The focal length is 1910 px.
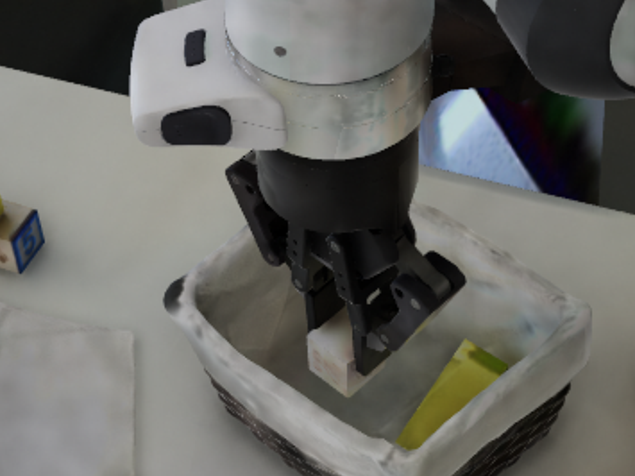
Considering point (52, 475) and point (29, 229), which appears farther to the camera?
point (29, 229)

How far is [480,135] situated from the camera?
169.3 centimetres

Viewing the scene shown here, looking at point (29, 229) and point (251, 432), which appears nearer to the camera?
point (251, 432)

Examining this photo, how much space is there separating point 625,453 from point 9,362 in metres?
0.34

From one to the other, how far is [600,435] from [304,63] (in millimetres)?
345

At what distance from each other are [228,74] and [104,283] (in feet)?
1.12

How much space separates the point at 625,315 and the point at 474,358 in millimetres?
110

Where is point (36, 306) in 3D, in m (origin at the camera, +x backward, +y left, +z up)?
(-1.111, 0.163, -0.040)

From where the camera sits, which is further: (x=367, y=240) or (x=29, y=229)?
(x=29, y=229)

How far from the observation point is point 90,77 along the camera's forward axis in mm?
1633

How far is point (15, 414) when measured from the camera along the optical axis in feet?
3.46

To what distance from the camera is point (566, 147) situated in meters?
1.80

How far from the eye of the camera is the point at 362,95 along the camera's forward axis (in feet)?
2.58

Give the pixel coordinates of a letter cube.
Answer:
[20,233]

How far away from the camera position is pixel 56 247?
1142 mm

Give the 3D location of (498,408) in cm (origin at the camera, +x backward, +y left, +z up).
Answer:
(-94.1, -8.9, -8.4)

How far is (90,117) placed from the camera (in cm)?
121.6

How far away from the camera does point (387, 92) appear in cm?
79.1
